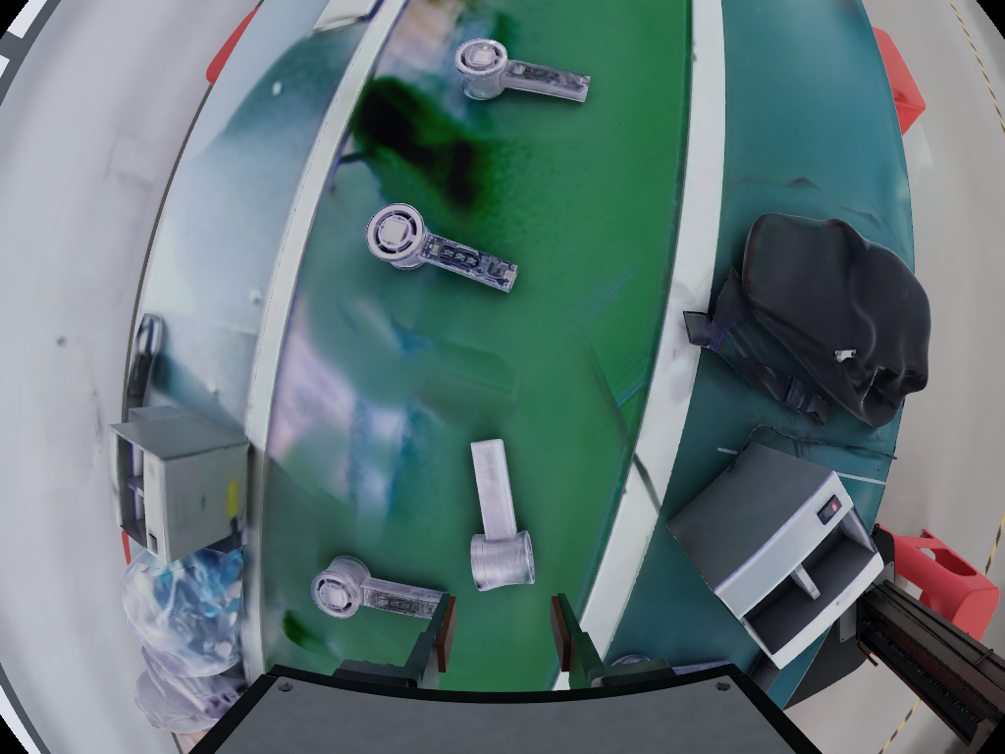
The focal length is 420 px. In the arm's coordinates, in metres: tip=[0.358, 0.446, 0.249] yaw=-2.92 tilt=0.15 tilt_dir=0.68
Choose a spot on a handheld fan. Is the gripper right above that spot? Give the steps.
Handheld fan: at (500, 548)
Where the gripper would land: (534, 490)
Error right in the image: about -0.028 m
Error up in the image: about -0.046 m
Image right, in the arm's axes = (cos(yaw), sin(yaw)) = (cos(-2.92), sin(-2.92)) = (-0.976, -0.220)
Image up, in the arm's axes = (-sin(yaw), cos(yaw)) = (0.220, -0.976)
Move = error right * image right + error up * image up = -0.028 * (-0.976, -0.220) + (-0.046) * (0.220, -0.976) = (0.017, 0.051) m
New position = tip + move = (0.358, 0.446) + (0.017, 0.051) = (0.375, 0.497) m
Length of the move = sqrt(0.017^2 + 0.051^2) = 0.054 m
Lined up (within 0.02 m)? 0.054 >= 0.02, so no
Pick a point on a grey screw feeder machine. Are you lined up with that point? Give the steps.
Grey screw feeder machine: at (746, 533)
Where the gripper would land: (534, 490)
Error right in the image: about 0.168 m
Error up in the image: about -0.001 m
Image right, in the arm's axes = (cos(yaw), sin(yaw)) = (cos(-2.92), sin(-2.92)) = (-0.976, -0.220)
Image up, in the arm's axes = (-sin(yaw), cos(yaw)) = (0.220, -0.976)
Move = error right * image right + error up * image up = 0.168 * (-0.976, -0.220) + (-0.001) * (0.220, -0.976) = (-0.164, -0.036) m
New position = tip + move = (0.358, 0.446) + (-0.164, -0.036) = (0.194, 0.410) m
Length of the move = sqrt((-0.164)^2 + (-0.036)^2) = 0.168 m
Lined up (within 0.02 m)? 0.168 >= 0.02, so no
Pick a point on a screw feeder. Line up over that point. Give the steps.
Screw feeder: at (165, 466)
Where the gripper would land: (534, 490)
Error right in the image: about -0.343 m
Error up in the image: about 0.026 m
Image right, in the arm's axes = (cos(yaw), sin(yaw)) = (cos(-2.92), sin(-2.92)) = (-0.976, -0.220)
Image up, in the arm's axes = (-sin(yaw), cos(yaw)) = (0.220, -0.976)
Move = error right * image right + error up * image up = -0.343 * (-0.976, -0.220) + 0.026 * (0.220, -0.976) = (0.340, 0.050) m
New position = tip + move = (0.358, 0.446) + (0.340, 0.050) = (0.698, 0.496) m
Length of the move = sqrt(0.340^2 + 0.050^2) = 0.344 m
Lined up before moving (within 0.02 m)? 0.344 >= 0.02, so no
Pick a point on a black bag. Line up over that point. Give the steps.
Black bag: at (827, 296)
Where the gripper would land: (534, 490)
Error right in the image: about 0.282 m
Error up in the image: about 0.190 m
Image right, in the arm's axes = (cos(yaw), sin(yaw)) = (cos(-2.92), sin(-2.92)) = (-0.976, -0.220)
Image up, in the arm's axes = (-sin(yaw), cos(yaw)) = (0.220, -0.976)
Move = error right * image right + error up * image up = 0.282 * (-0.976, -0.220) + 0.190 * (0.220, -0.976) = (-0.233, -0.247) m
New position = tip + move = (0.358, 0.446) + (-0.233, -0.247) = (0.125, 0.199) m
Length of the move = sqrt((-0.233)^2 + (-0.247)^2) = 0.340 m
Lined up before moving (within 0.02 m)? 0.340 >= 0.02, so no
